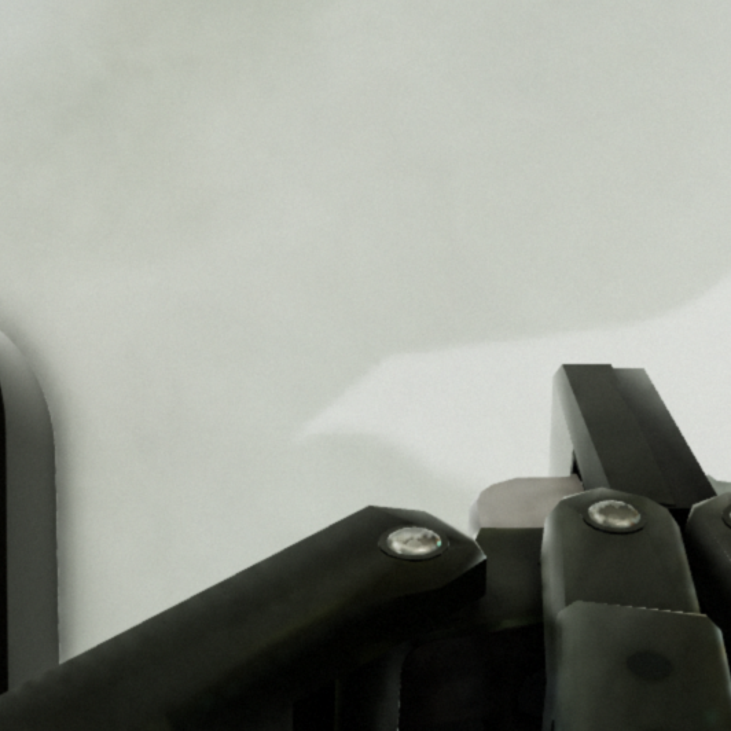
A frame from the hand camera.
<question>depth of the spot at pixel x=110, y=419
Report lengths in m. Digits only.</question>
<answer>0.441</answer>
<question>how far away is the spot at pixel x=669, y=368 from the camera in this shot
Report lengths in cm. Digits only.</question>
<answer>40.9</answer>
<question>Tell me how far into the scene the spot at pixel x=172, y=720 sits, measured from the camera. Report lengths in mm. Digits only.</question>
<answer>96</answer>
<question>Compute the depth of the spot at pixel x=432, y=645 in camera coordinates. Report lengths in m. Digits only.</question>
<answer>0.117</answer>
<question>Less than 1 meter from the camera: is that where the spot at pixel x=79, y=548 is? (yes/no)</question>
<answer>Yes</answer>
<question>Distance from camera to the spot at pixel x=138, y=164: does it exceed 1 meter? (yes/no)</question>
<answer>No</answer>
